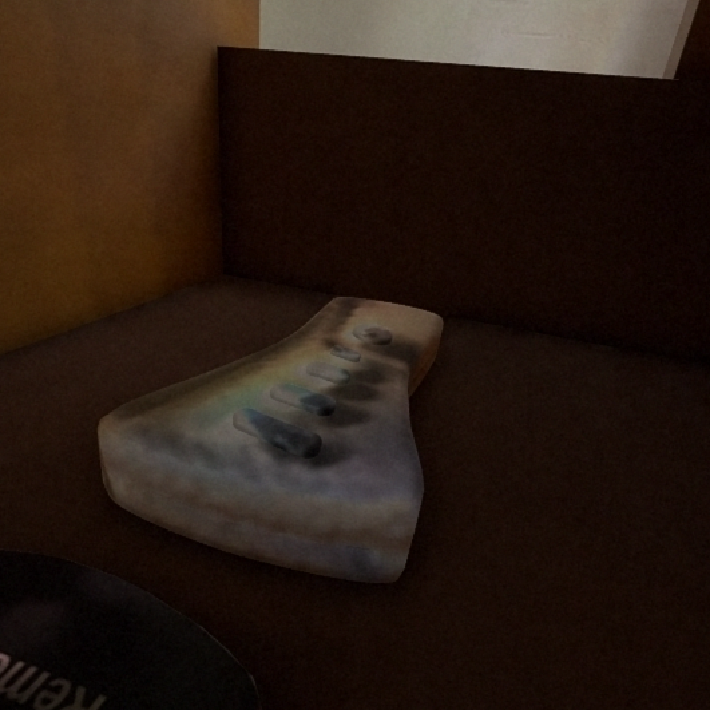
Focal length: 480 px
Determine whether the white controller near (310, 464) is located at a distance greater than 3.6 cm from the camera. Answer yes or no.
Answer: Yes.
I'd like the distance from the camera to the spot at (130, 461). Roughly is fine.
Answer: 9 cm.
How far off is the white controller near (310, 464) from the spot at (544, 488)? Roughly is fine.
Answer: 7 cm.
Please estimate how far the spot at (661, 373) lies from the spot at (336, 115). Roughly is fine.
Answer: 18 cm.
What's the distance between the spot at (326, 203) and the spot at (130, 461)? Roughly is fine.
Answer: 19 cm.
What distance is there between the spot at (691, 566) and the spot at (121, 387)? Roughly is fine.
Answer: 15 cm.
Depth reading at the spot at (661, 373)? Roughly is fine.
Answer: 20 cm.
